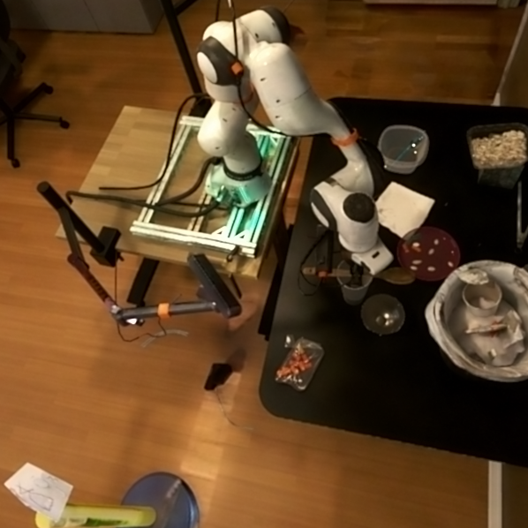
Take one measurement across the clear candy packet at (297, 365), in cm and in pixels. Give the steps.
Physical size ≈ 13.6 cm
Opposite edges: (290, 384), (307, 340)
Apparent size = √((307 − 290)² + (384 − 340)²) = 47 px
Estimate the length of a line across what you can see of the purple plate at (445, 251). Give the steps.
Physical size ≈ 18.8 cm
Opposite edges: (397, 253), (460, 253)
Apparent size = 460 − 397 = 63 px
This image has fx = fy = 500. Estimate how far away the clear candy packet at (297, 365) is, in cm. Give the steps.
Distance = focal length × physical size ÷ apparent size = 500 × 13.6 ÷ 47 = 144.7 cm
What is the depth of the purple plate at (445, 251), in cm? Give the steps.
Distance = focal length × physical size ÷ apparent size = 500 × 18.8 ÷ 63 = 149.2 cm
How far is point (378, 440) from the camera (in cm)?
195.2
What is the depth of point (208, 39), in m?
1.020
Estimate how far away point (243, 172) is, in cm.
152.6
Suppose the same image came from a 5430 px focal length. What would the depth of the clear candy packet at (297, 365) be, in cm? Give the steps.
Distance = focal length × physical size ÷ apparent size = 5430 × 13.6 ÷ 47 = 1571.2 cm
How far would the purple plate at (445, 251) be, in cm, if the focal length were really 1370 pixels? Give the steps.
Distance = focal length × physical size ÷ apparent size = 1370 × 18.8 ÷ 63 = 408.8 cm
